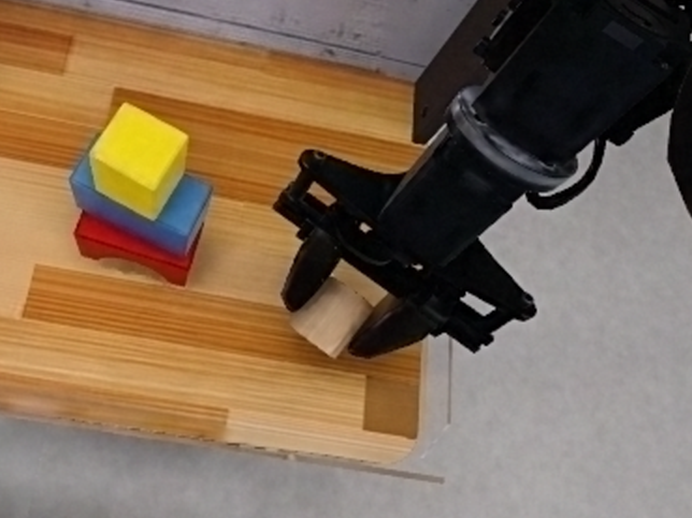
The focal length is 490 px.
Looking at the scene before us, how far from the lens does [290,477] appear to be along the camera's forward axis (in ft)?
2.465

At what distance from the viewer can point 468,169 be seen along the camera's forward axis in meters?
0.169

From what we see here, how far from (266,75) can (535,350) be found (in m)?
0.825

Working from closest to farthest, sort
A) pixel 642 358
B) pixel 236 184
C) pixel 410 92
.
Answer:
pixel 236 184, pixel 410 92, pixel 642 358

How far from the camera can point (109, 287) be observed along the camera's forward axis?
0.790 ft

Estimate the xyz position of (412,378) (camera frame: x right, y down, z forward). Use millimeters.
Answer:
(30, 70, 292)

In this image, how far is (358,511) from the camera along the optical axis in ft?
2.546

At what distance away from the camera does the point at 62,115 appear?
26.5cm

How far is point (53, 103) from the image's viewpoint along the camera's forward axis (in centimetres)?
26.5

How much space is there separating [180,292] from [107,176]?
0.090 metres

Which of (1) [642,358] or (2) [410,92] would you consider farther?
(1) [642,358]

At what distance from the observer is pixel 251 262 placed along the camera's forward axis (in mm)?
278

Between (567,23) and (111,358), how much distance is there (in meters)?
0.216

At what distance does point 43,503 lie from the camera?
23.12 inches

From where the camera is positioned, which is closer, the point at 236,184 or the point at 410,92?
the point at 236,184

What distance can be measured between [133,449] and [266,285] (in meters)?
0.555

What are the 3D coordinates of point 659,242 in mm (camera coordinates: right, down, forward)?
(561, -13, 1202)
